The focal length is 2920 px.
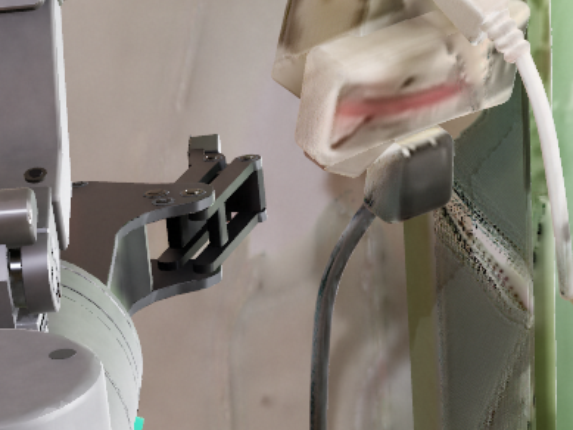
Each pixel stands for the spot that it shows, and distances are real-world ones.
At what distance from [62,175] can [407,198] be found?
45.1 centimetres

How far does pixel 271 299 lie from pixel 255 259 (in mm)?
22

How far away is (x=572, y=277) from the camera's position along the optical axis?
1.119 meters

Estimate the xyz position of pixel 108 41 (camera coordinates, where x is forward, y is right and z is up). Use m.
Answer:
(1.171, -0.071, 0.069)

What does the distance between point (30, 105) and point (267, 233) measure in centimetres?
57.5

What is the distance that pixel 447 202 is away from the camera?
1104 millimetres

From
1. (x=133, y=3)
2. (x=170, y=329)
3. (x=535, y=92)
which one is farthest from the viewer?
(x=170, y=329)

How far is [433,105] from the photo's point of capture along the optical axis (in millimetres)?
1072

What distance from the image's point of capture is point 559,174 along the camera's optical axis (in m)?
1.068

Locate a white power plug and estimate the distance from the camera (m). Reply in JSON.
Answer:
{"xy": [485, 2], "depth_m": 1.037}

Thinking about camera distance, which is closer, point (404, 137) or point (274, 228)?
point (404, 137)

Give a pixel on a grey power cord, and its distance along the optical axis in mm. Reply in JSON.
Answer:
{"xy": [429, 180], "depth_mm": 1093}

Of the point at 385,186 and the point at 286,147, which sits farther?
the point at 286,147

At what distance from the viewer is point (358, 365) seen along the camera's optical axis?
1.274m

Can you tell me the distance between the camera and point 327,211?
122.9cm

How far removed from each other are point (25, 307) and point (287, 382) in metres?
0.642

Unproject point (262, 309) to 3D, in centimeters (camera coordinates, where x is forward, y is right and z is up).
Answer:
(125.1, -1.0, -4.1)

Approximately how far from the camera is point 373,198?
1099 mm

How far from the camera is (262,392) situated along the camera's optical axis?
1.274 meters
